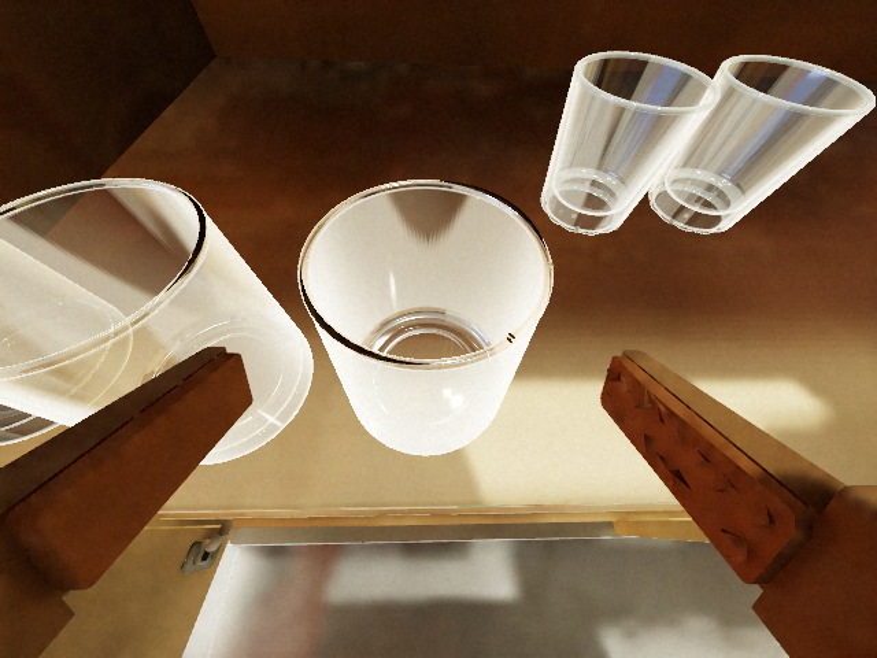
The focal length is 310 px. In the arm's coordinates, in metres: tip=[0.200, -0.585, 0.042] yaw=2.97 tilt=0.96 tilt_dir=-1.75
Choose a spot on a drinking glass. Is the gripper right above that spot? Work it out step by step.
Drinking glass: pixel (422, 295)
Spot straight below the gripper: (426, 444)
Error right in the image ≈ -0.004 m
Error up in the image ≈ 0.073 m
Image right, in the arm's axes = (cos(yaw), sin(yaw)) = (cos(2.97), sin(2.97)) = (-0.985, 0.171)
Image up, in the arm's axes = (-sin(yaw), cos(yaw)) = (-0.171, -0.985)
Move = error right × image right + error up × image up = -0.004 × (-0.985, 0.171) + 0.073 × (-0.171, -0.985) = (-0.009, -0.073) m
Target = tip + move = (0.200, -0.585) + (-0.009, -0.073) = (0.191, -0.658) m
Length of the move = √((-0.009)² + (-0.073)²) = 0.074 m
Lined up (within 0.02 m)? 0.074 ≥ 0.02, so no
